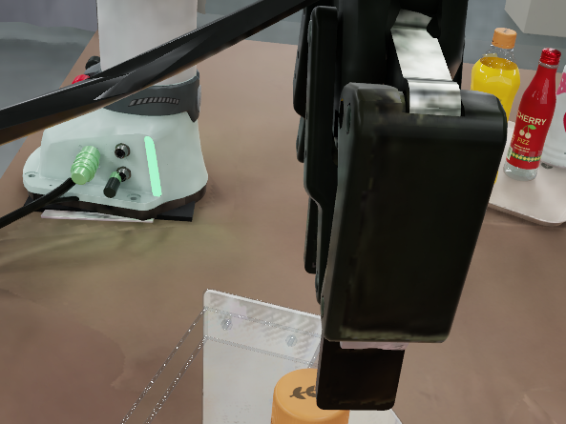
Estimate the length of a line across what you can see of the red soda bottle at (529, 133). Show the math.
Physical size ≈ 17.0 cm
Endpoints: (518, 180), (547, 64)
Size in pixels = √((547 − 518)² + (180 − 64)²) = 120 px
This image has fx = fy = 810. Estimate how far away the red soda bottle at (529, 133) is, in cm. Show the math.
Depth = focal length × physical size / size in pixels = 810 × 17.0 / 120 = 114.8 cm
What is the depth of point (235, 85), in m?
1.375
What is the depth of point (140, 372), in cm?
76.0
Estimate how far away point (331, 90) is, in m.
0.181
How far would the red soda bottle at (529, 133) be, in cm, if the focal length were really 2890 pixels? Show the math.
Depth = focal length × physical size / size in pixels = 2890 × 17.0 / 120 = 409.4 cm
